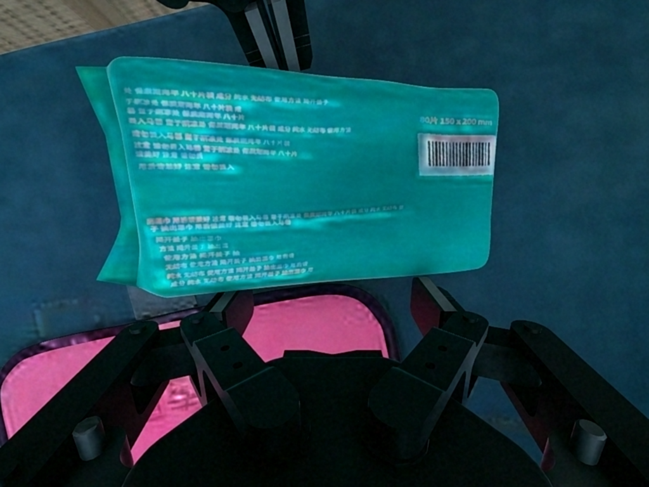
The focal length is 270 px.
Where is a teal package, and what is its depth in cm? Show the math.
Position in the image: (363, 192)
Endpoints: (112, 174), (491, 199)
Span in the image = √((491 − 112)² + (199 − 174)²) = 380 px
True span ≈ 18.3 cm
Depth = focal length × true span ÷ span in the image = 270 × 18.3 ÷ 380 = 13.0 cm
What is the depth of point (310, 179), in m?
0.12
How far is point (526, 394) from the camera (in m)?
0.09
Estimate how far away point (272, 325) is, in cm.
19.4
